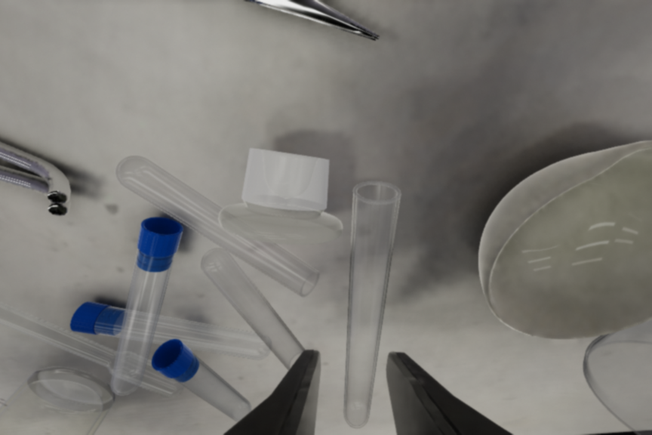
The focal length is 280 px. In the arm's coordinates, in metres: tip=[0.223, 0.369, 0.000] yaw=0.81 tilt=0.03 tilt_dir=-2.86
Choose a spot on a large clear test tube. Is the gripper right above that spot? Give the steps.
Large clear test tube: at (376, 223)
Spot straight below the gripper: (353, 321)
Gap right in the image ≈ 0.005 m
Gap up in the image ≈ 0.049 m
Image right, in the arm's axes = (cos(yaw), sin(yaw)) = (cos(0.81), sin(0.81)) = (0.689, 0.724)
Image up, in the arm's axes = (-sin(yaw), cos(yaw)) = (-0.724, 0.689)
Move = gap right * image right + gap up * image up = 0.005 * (0.689, 0.724) + 0.049 * (-0.724, 0.689) = (-0.032, 0.037) m
Target = tip + move = (0.223, 0.369) + (-0.032, 0.037) = (0.191, 0.406) m
Length of the move = sqrt((-0.032)^2 + 0.037^2) = 0.049 m
Lined up (within 0.02 m)? 0.049 >= 0.02, so no
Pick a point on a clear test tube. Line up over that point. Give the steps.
Clear test tube: at (277, 257)
Spot straight below the gripper: (353, 321)
Gap right in the image ≈ -0.029 m
Gap up in the image ≈ 0.030 m
Image right, in the arm's axes = (cos(yaw), sin(yaw)) = (cos(0.81), sin(0.81)) = (0.689, 0.724)
Image up, in the arm's axes = (-sin(yaw), cos(yaw)) = (-0.724, 0.689)
Move = gap right * image right + gap up * image up = -0.029 * (0.689, 0.724) + 0.030 * (-0.724, 0.689) = (-0.042, 0.000) m
Target = tip + move = (0.223, 0.369) + (-0.042, 0.000) = (0.181, 0.369) m
Length of the move = sqrt((-0.042)^2 + 0.000^2) = 0.042 m
Lined up before the move (within 0.02 m)? 0.042 >= 0.02, so no
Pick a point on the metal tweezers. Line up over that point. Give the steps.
Metal tweezers: at (312, 12)
Spot straight below the gripper: (353, 321)
Gap right in the image ≈ -0.013 m
Gap up in the image ≈ 0.102 m
Image right, in the arm's axes = (cos(yaw), sin(yaw)) = (cos(0.81), sin(0.81)) = (0.689, 0.724)
Image up, in the arm's axes = (-sin(yaw), cos(yaw)) = (-0.724, 0.689)
Move = gap right * image right + gap up * image up = -0.013 * (0.689, 0.724) + 0.102 * (-0.724, 0.689) = (-0.083, 0.061) m
Target = tip + move = (0.223, 0.369) + (-0.083, 0.061) = (0.140, 0.430) m
Length of the move = sqrt((-0.083)^2 + 0.061^2) = 0.103 m
Lined up before the move (within 0.02 m)? 0.103 >= 0.02, so no
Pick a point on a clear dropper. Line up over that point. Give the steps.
Clear dropper: at (20, 319)
Spot straight below the gripper: (353, 321)
Gap right in the image ≈ -0.153 m
Gap up in the image ≈ -0.013 m
Image right, in the arm's axes = (cos(yaw), sin(yaw)) = (cos(0.81), sin(0.81)) = (0.689, 0.724)
Image up, in the arm's axes = (-sin(yaw), cos(yaw)) = (-0.724, 0.689)
Move = gap right * image right + gap up * image up = -0.153 * (0.689, 0.724) + (-0.013) * (-0.724, 0.689) = (-0.096, -0.120) m
Target = tip + move = (0.223, 0.369) + (-0.096, -0.120) = (0.127, 0.249) m
Length of the move = sqrt((-0.096)^2 + (-0.120)^2) = 0.154 m
Lined up before the move (within 0.02 m)? 0.154 >= 0.02, so no
